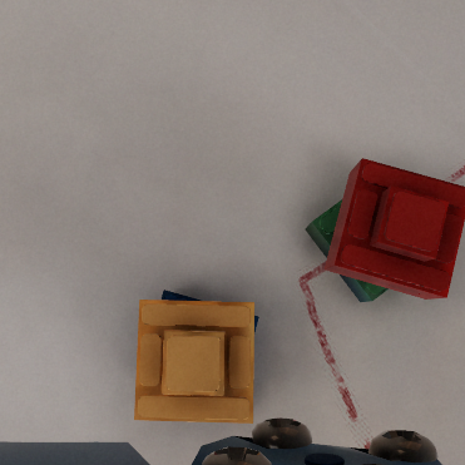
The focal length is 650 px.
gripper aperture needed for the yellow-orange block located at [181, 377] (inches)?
1.3 inches
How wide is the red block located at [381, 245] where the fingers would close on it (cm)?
3.5 centimeters
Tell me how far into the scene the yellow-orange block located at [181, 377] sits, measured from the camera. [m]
0.165 meters
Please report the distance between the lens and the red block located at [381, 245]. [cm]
17.5 centimeters
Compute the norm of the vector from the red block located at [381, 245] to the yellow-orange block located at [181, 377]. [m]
0.064 meters
